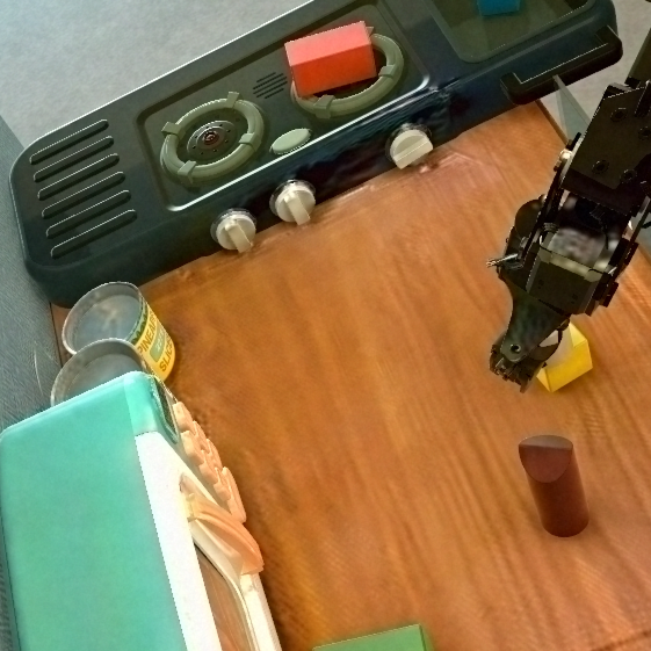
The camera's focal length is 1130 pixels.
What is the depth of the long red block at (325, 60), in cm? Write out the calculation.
Real size: about 6.0 cm
Edges: (291, 70), (372, 47)
Apparent size = sqrt((372 - 291)^2 + (70 - 47)^2) = 84 px
Depth = focal length * real size / apparent size = 1130 * 6.0 / 84 = 80.7 cm
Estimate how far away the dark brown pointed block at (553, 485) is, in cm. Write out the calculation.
Real size: about 2.7 cm
Edges: (530, 491), (581, 479)
Apparent size = sqrt((581 - 530)^2 + (491 - 479)^2) = 52 px
Depth = focal length * real size / apparent size = 1130 * 2.7 / 52 = 58.7 cm
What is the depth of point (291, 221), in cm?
83.7
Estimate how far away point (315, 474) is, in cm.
71.2
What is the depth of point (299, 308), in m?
0.794
